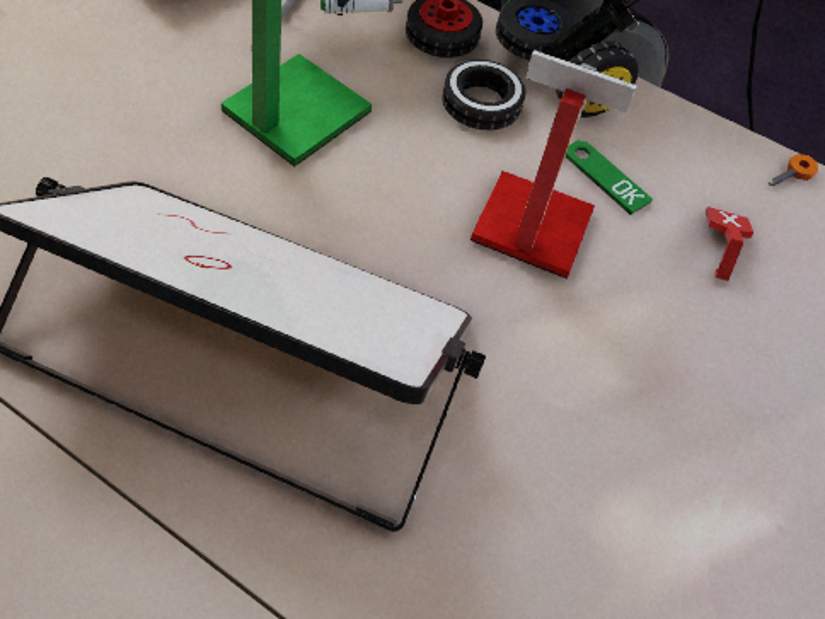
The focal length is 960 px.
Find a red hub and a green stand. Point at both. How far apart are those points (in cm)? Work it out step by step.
Red hub: at (445, 12), depth ≈ 89.0 cm
Green stand: at (276, 101), depth ≈ 78.7 cm
Gap in the image plane ≈ 17.2 cm
Depth gap = 89.0 - 78.7 = 10.3 cm
Total distance = √(gap in the image plane² + depth gap²) = √(17.2² + 10.3²) = 20.0 cm
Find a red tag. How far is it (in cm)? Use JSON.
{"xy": [732, 220], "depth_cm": 77.4}
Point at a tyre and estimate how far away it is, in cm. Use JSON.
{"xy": [520, 43], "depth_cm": 85.8}
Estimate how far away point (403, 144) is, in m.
0.82
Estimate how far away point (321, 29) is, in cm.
91.3
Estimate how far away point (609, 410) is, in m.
0.67
